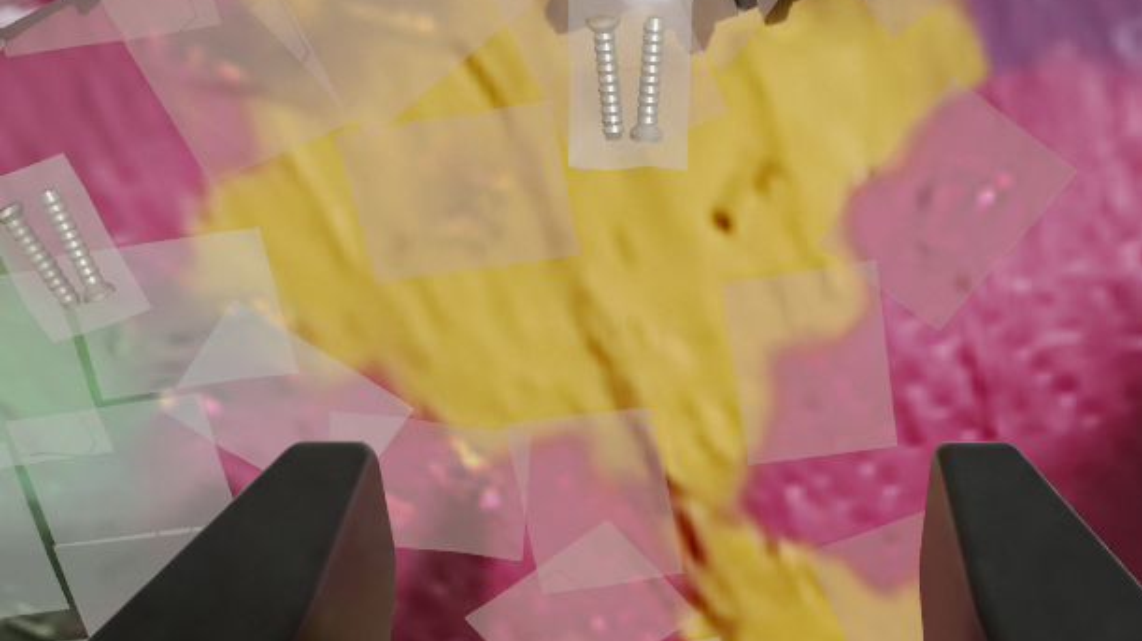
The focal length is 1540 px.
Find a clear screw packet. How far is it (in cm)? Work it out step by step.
Pixel: (612, 75)
Endpoints: (570, 76), (689, 76)
Size in the image = 689 - 570 = 119 px
Real size ≈ 1.5 cm
Distance from the camera = focal length * real size / size in the image = 1540 * 1.5 / 119 = 19.4 cm
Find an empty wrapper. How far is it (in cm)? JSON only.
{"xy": [279, 378], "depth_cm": 21.1}
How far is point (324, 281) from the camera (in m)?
0.206
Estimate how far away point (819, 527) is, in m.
0.222
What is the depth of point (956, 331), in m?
0.209
